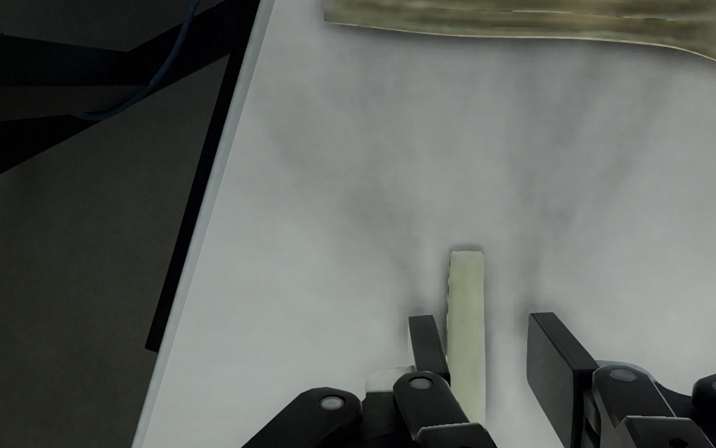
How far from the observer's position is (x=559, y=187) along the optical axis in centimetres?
16.7

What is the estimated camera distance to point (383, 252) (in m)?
0.171

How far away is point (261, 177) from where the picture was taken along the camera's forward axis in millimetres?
167

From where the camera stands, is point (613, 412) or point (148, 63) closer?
point (613, 412)

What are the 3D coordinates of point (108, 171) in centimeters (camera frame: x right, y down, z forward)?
(-43.9, -9.2, 105.7)

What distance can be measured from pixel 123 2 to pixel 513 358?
39.73 inches

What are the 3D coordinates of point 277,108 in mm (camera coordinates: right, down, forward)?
(-22, -31, 162)

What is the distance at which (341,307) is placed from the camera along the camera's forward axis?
17.5 centimetres

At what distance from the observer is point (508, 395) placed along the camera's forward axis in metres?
0.181

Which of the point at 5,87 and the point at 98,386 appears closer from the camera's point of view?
the point at 5,87

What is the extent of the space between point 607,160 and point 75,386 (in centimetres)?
120.9

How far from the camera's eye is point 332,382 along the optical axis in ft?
0.593

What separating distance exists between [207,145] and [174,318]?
4.76 inches

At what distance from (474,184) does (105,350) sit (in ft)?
3.688

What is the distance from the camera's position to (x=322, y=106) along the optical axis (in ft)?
0.532

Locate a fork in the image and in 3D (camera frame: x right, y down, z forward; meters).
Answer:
(711, 29), at (0.090, -0.049, 0.149)

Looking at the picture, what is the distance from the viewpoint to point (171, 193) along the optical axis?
1065 mm
